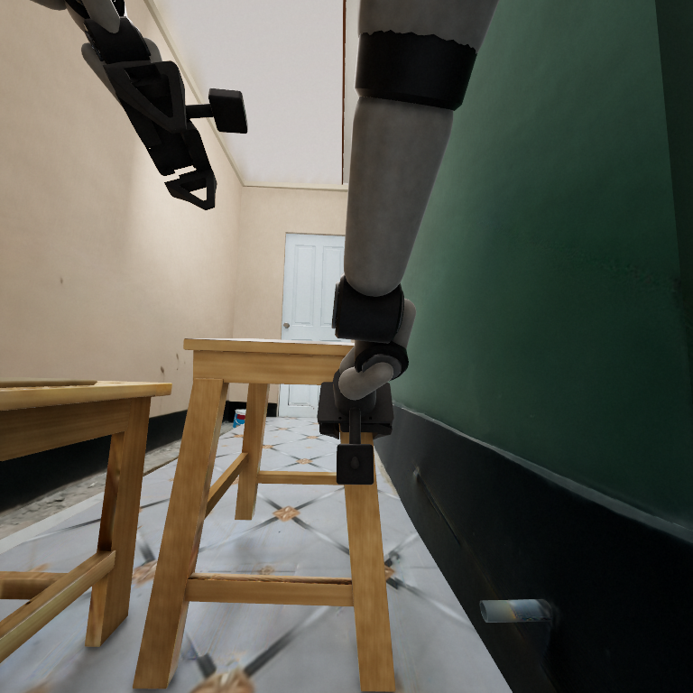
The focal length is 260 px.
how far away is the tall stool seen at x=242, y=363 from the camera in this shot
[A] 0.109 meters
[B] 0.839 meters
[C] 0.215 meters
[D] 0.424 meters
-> D
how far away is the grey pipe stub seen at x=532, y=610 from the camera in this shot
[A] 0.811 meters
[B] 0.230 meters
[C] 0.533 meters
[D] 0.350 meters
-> D
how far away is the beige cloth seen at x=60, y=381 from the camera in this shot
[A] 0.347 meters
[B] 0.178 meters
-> A
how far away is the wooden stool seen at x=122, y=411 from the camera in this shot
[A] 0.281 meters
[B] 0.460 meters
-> B
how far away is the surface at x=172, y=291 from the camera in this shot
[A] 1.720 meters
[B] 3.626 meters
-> A
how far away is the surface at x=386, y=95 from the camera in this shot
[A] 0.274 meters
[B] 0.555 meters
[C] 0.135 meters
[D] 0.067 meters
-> C
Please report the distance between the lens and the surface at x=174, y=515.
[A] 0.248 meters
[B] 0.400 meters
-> B
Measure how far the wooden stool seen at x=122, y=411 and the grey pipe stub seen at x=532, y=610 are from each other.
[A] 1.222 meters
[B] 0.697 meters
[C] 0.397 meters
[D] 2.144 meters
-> B
